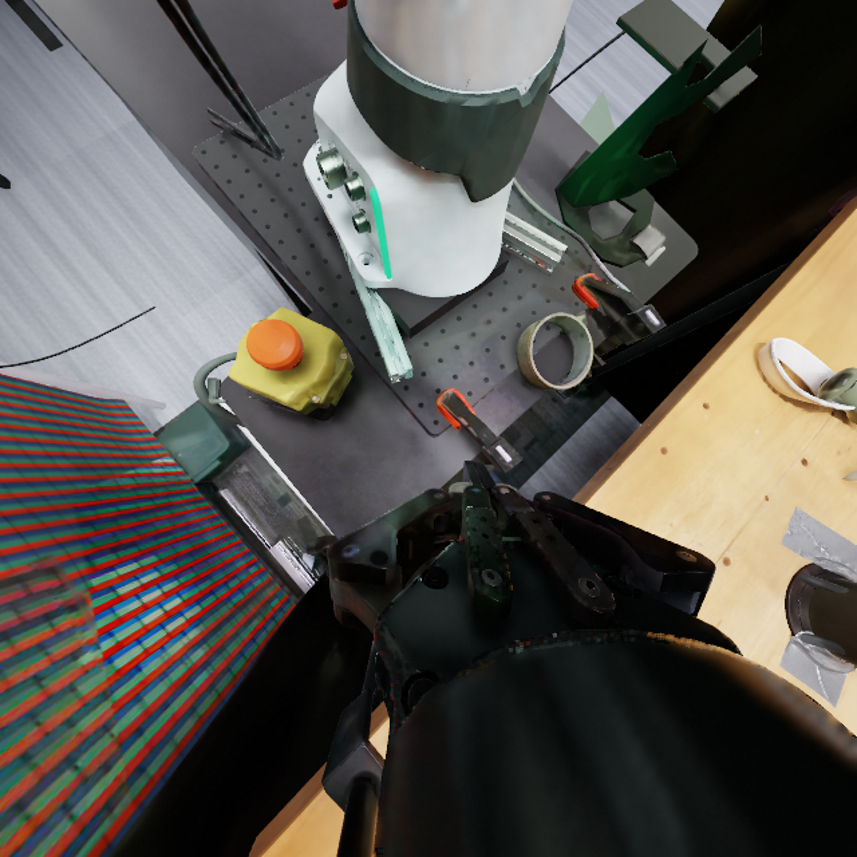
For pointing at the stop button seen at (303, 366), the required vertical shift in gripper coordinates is up.
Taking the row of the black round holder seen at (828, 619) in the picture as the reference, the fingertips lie above it.
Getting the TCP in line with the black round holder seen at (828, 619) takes 369 mm right and 176 mm down.
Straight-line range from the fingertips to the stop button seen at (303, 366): 175 mm.
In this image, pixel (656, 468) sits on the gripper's right.
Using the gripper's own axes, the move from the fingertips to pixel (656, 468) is 228 mm right, 45 mm down and 111 mm forward.
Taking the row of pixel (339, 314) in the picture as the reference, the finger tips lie below it.
